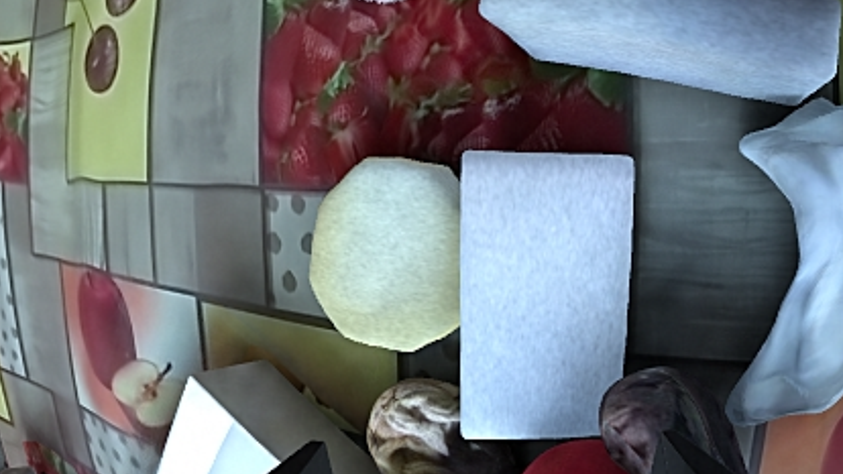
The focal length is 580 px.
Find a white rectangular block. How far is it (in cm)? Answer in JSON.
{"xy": [518, 314], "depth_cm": 16.6}
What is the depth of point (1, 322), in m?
0.343
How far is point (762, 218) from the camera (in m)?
0.168
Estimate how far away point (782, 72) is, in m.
0.123
